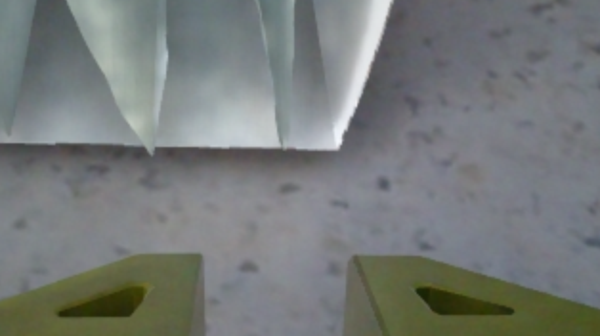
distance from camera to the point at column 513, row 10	19.8 centimetres
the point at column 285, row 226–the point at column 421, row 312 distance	9.3 centimetres
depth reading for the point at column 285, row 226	16.4 centimetres
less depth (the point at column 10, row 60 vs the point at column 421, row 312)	the point at column 421, row 312
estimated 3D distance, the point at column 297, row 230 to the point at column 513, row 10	6.3 centimetres
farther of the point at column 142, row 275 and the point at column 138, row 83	the point at column 138, row 83
